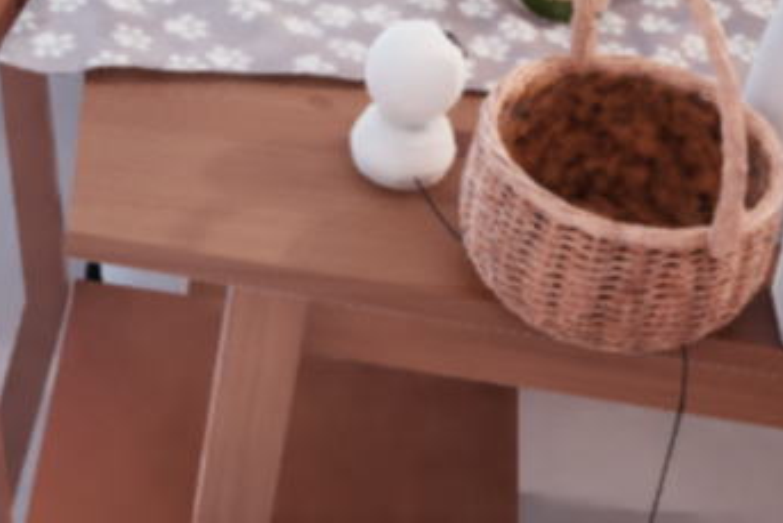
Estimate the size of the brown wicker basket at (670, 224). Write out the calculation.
Physical size ≈ 23.1 cm
Edges: (540, 328), (721, 28)
Apparent size = sqrt((721 - 540)^2 + (328 - 28)^2) = 350 px
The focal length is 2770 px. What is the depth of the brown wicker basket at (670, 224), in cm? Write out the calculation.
Depth = focal length * physical size / apparent size = 2770 * 23.1 / 350 = 182.8 cm
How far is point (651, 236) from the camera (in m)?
1.702
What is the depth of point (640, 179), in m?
1.896
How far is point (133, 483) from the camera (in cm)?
204.2
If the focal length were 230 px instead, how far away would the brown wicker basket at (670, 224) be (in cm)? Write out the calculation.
Depth = focal length * physical size / apparent size = 230 * 23.1 / 350 = 15.2 cm
